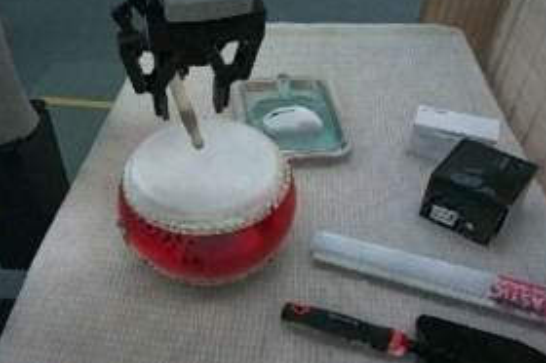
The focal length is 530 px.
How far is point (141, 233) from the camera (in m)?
0.651
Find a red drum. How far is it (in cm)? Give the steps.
Pixel: (192, 194)
Edges: (117, 201), (296, 201)
Apparent size = 296 − 117 = 179 px
Physical size ≈ 22.7 cm
Depth = focal length × physical size / apparent size = 530 × 22.7 / 179 = 67.2 cm
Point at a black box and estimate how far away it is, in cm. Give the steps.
Pixel: (486, 205)
Edges: (435, 170), (518, 210)
Apparent size = √((518 − 435)² + (210 − 170)²) = 92 px
Physical size ≈ 12.6 cm
Depth = focal length × physical size / apparent size = 530 × 12.6 / 92 = 72.6 cm
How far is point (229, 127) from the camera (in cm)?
73.8
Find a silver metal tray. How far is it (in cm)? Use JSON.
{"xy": [309, 82], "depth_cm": 104.7}
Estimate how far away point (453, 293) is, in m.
0.644
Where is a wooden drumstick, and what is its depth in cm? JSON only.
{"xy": [178, 98], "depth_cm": 59.9}
